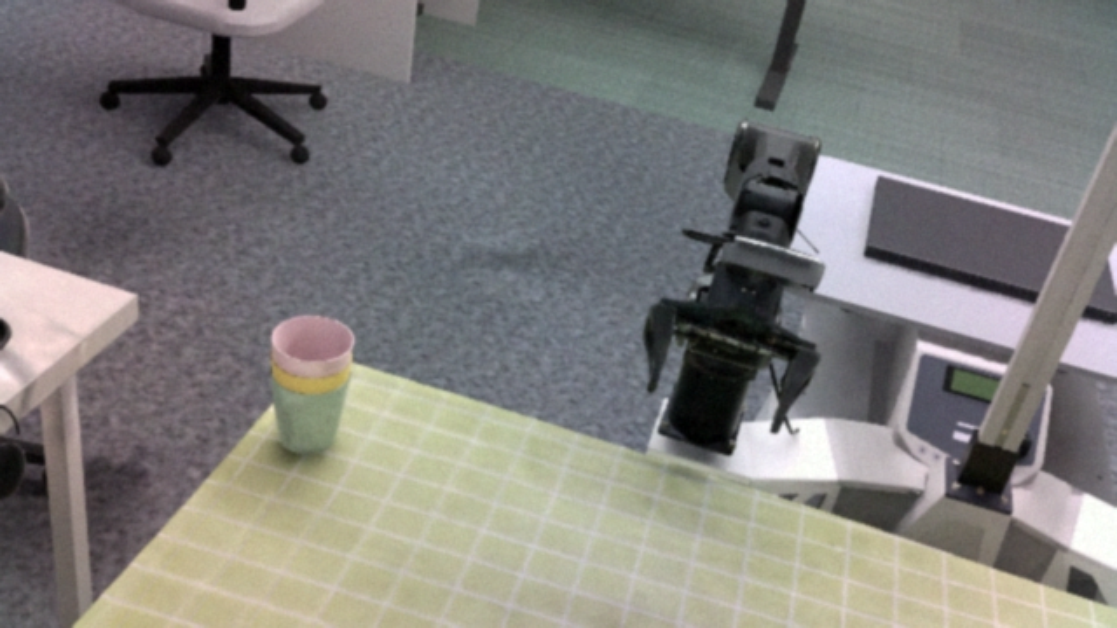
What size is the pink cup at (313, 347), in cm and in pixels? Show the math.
Actual size ≈ 7.4 cm
Edges: (272, 347), (352, 347)
Size in the image = 352 − 272 = 80 px
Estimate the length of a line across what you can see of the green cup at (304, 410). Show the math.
Actual size ≈ 6.4 cm
Edges: (274, 408), (341, 414)
Size in the image = √((341 − 274)² + (414 − 408)²) = 67 px
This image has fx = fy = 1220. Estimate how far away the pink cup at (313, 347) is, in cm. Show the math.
Depth = focal length × actual size / size in the image = 1220 × 7.4 / 80 = 112.8 cm
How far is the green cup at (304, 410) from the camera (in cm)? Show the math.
Depth = focal length × actual size / size in the image = 1220 × 6.4 / 67 = 116.5 cm
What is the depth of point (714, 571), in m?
1.139
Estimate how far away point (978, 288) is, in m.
1.554
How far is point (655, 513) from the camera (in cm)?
119.4
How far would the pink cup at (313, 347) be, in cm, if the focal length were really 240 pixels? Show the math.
Depth = focal length × actual size / size in the image = 240 × 7.4 / 80 = 22.2 cm
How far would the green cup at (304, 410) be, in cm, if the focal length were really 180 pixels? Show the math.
Depth = focal length × actual size / size in the image = 180 × 6.4 / 67 = 17.2 cm
